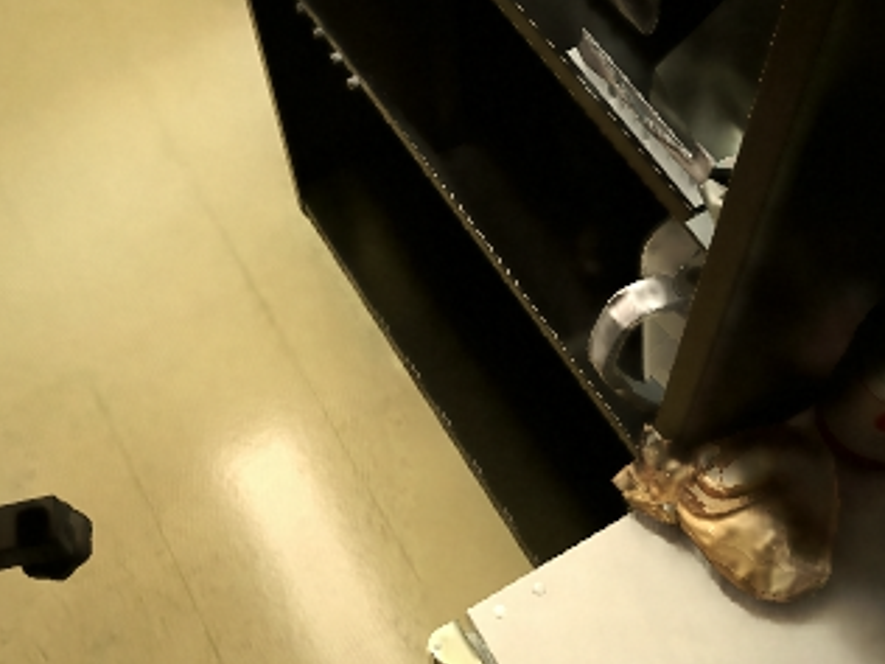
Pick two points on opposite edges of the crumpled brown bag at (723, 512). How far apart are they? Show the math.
True size ≈ 14.9 cm
Edges: (638, 512), (837, 512)
Size in the image = 837 − 638 = 199 px
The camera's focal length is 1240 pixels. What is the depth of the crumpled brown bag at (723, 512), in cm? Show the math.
Depth = focal length × true size / size in the image = 1240 × 14.9 / 199 = 92.8 cm
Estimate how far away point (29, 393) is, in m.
2.015
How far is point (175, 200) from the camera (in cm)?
218.7
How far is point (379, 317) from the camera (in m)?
1.980
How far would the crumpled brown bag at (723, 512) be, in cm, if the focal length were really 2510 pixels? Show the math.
Depth = focal length × true size / size in the image = 2510 × 14.9 / 199 = 187.9 cm
